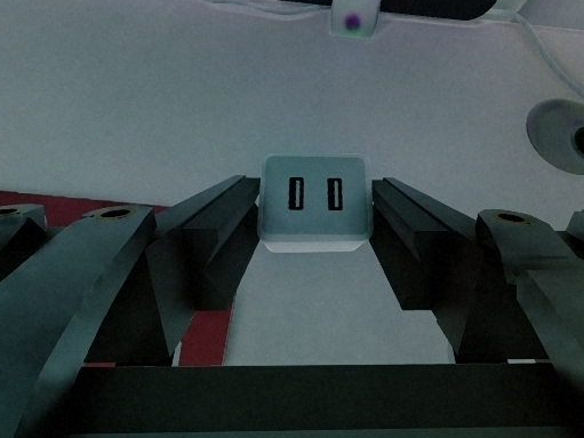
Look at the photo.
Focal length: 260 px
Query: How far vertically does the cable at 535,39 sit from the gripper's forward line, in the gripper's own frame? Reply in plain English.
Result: I'd say 10.5 centimetres up.
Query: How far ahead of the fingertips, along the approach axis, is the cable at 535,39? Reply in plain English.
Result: Around 16.1 centimetres to go.
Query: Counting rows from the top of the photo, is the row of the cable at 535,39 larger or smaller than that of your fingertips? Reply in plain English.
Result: The row number is smaller for the cable at 535,39.
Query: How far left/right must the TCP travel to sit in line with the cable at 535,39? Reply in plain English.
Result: Something like 20.3 centimetres to the right.
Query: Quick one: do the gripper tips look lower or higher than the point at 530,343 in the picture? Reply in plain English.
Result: In the picture, the gripper tips appear higher than the point at 530,343.
